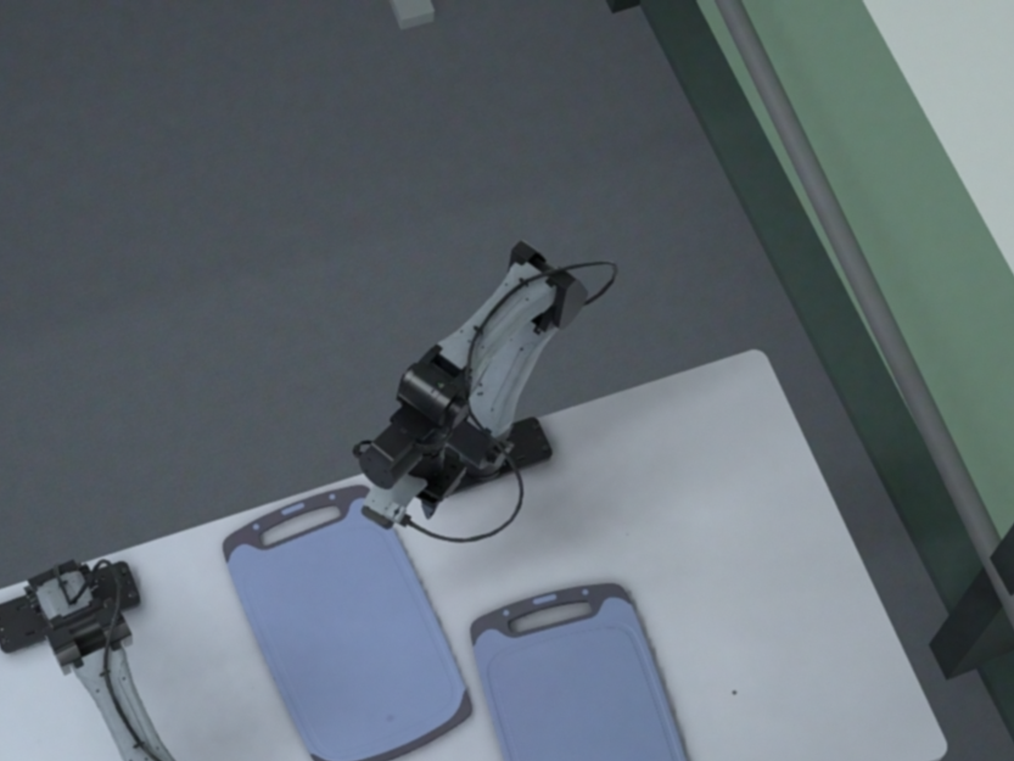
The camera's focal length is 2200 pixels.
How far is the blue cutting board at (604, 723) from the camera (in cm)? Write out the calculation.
Physical span ≈ 23.9 cm
Edge pixels: (504, 757), (668, 702)
Span in pixels = √((668 - 504)² + (757 - 702)²) = 173 px
Distance = focal length × physical span / span in pixels = 2200 × 23.9 / 173 = 303.9 cm
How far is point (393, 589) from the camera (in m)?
3.08
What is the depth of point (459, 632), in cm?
307.0
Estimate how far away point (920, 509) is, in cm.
399.2
